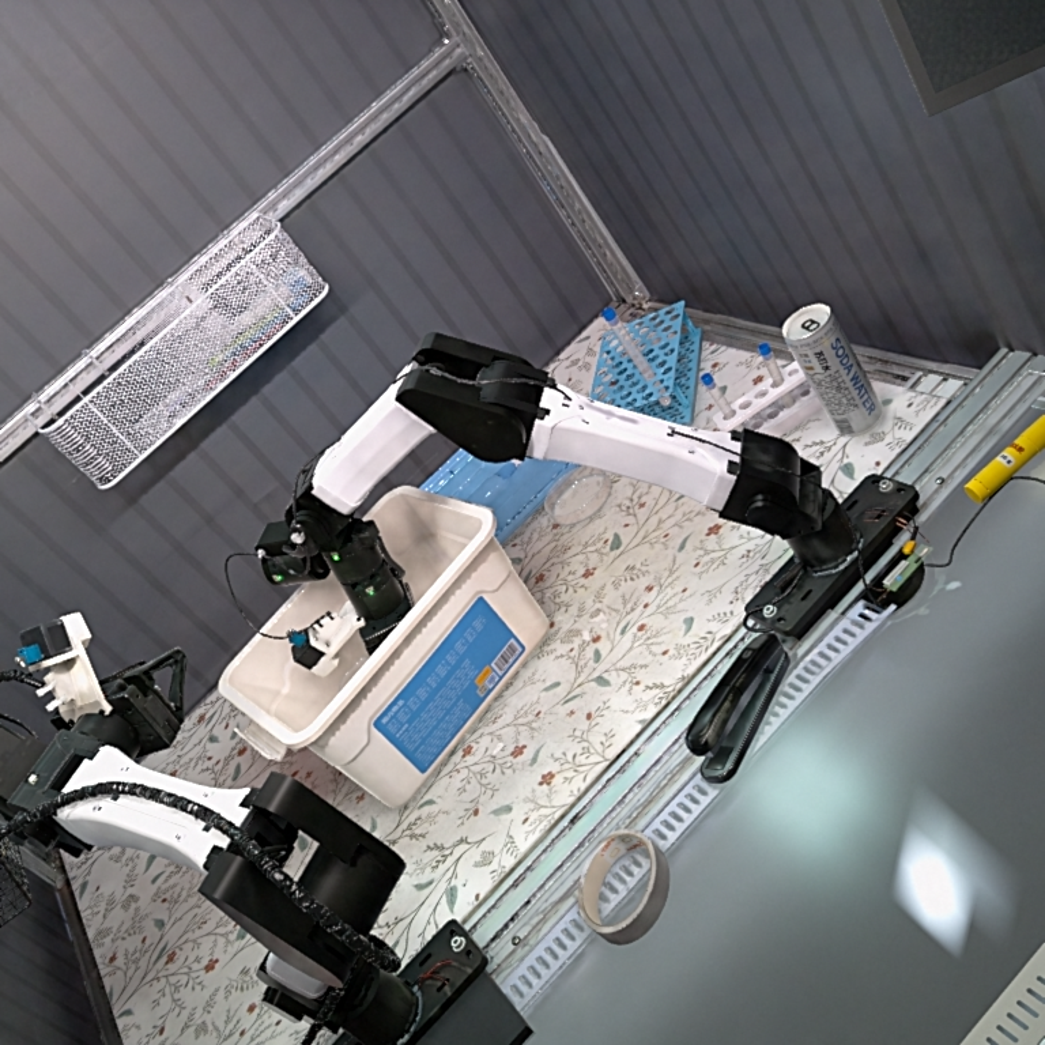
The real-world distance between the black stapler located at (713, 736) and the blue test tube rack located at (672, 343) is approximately 0.7 m.
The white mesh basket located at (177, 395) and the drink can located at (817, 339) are 0.8 m apart.
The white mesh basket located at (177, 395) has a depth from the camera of 1.5 m.
